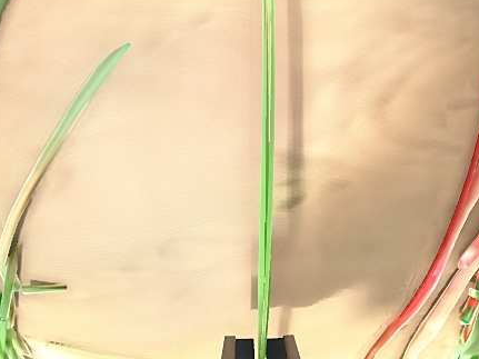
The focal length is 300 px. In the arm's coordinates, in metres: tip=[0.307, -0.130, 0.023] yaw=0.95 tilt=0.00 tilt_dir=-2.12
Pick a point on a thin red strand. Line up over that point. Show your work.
Thin red strand: pixel (463, 196)
Going straight down, the gripper lands at: (255, 303)
Gap right in the picture ≈ 0.108 m
Gap up in the picture ≈ 0.057 m
Picture right, in the arm's axes = (cos(yaw), sin(yaw)) = (cos(0.95), sin(0.95)) = (0.582, 0.813)
Picture up, in the arm's axes = (-sin(yaw), cos(yaw)) = (-0.813, 0.582)
Move = gap right · picture right + gap up · picture up = 0.108 · (0.582, 0.813) + 0.057 · (-0.813, 0.582) = (0.017, 0.121) m
Target = tip + move = (0.307, -0.130) + (0.017, 0.121) = (0.324, -0.009) m
Length of the move = √(0.017² + 0.121²) = 0.122 m
Lined up already (within 0.02 m)? 0.122 ≥ 0.02, so no
